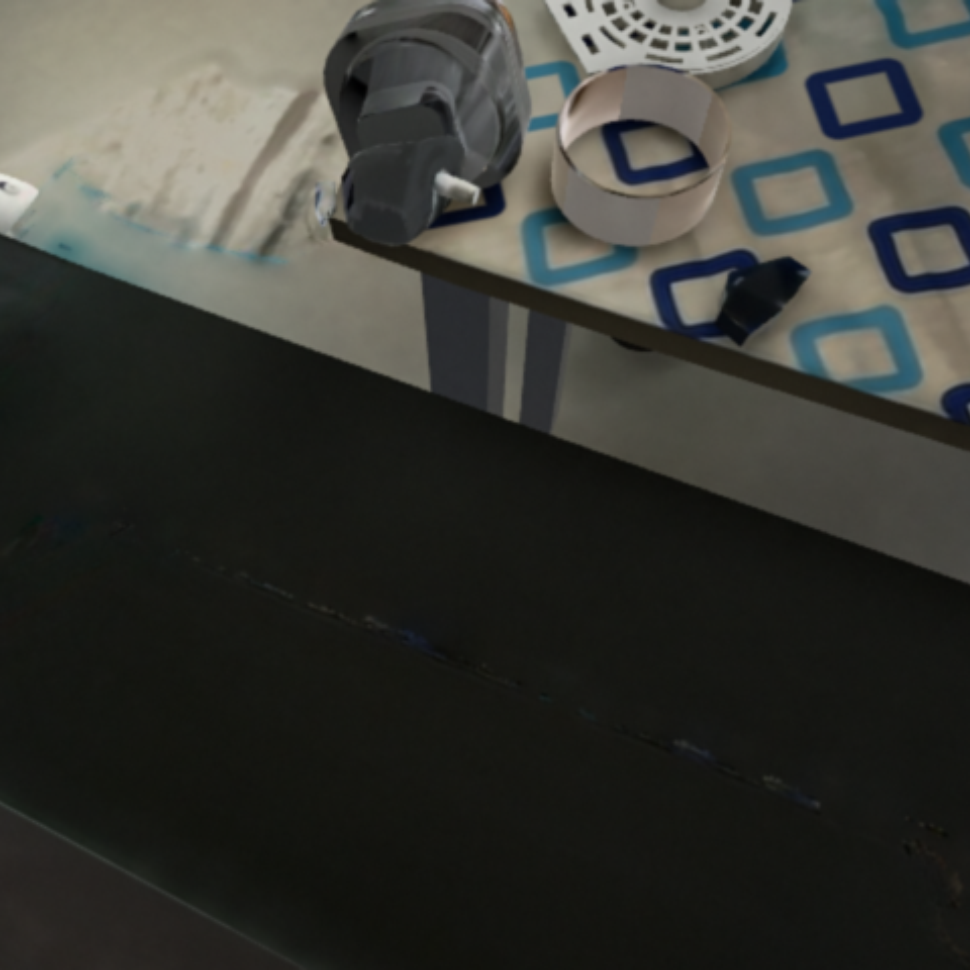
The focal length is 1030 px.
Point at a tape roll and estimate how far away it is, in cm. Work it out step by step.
Pixel: (704, 114)
Endpoints: (632, 246), (650, 64)
Apparent span = sqrt((650 - 632)^2 + (246 - 64)^2) = 183 px
True span ≈ 8.8 cm
Depth = focal length * true span / apparent span = 1030 * 8.8 / 183 = 49.5 cm
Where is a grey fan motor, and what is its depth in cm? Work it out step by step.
Pixel: (405, 93)
Endpoints: (339, 130), (531, 100)
Apparent span = sqrt((531 - 339)^2 + (130 - 100)^2) = 194 px
True span ≈ 9.1 cm
Depth = focal length * true span / apparent span = 1030 * 9.1 / 194 = 48.3 cm
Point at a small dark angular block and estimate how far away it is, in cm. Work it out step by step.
Pixel: (748, 310)
Endpoints: (722, 331), (784, 256)
Apparent span = sqrt((784 - 722)^2 + (331 - 256)^2) = 97 px
True span ≈ 4.5 cm
Depth = focal length * true span / apparent span = 1030 * 4.5 / 97 = 47.8 cm
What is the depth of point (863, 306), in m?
0.471
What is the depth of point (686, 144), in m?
0.516
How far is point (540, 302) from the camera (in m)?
0.499
